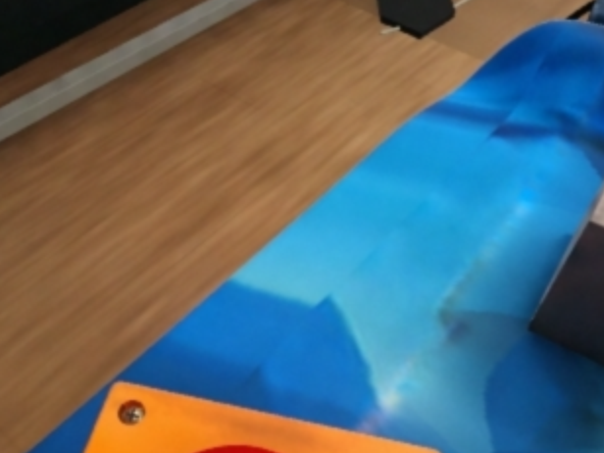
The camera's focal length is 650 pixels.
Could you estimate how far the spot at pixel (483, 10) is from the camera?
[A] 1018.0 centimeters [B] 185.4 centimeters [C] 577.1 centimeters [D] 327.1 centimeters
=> [B]
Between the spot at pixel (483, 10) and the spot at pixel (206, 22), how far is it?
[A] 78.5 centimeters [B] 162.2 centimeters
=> [A]
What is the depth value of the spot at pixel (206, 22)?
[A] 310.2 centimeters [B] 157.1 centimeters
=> [B]
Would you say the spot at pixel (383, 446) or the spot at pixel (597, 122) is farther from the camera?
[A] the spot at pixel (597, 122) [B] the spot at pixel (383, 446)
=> [A]
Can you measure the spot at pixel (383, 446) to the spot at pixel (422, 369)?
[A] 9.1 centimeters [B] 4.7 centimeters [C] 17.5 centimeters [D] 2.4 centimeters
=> [A]
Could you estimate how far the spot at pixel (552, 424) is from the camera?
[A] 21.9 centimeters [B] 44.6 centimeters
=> [A]
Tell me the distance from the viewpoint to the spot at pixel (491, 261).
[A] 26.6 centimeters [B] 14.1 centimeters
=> [A]
